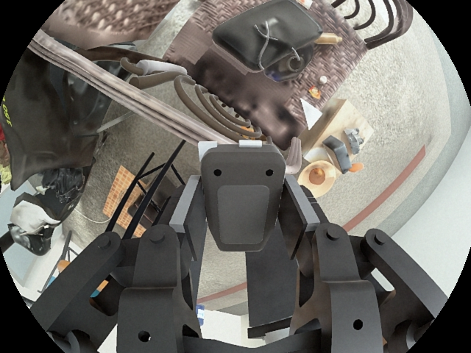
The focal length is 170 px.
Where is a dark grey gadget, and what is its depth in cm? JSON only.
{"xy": [228, 176], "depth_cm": 7.2}
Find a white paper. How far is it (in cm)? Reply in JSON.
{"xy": [311, 116], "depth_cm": 44.9}
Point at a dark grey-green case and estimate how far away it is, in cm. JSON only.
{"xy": [229, 39], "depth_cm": 29.1}
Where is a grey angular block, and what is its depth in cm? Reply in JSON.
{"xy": [337, 153], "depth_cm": 55.4}
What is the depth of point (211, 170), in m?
0.07
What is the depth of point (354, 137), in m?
0.59
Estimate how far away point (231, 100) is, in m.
0.44
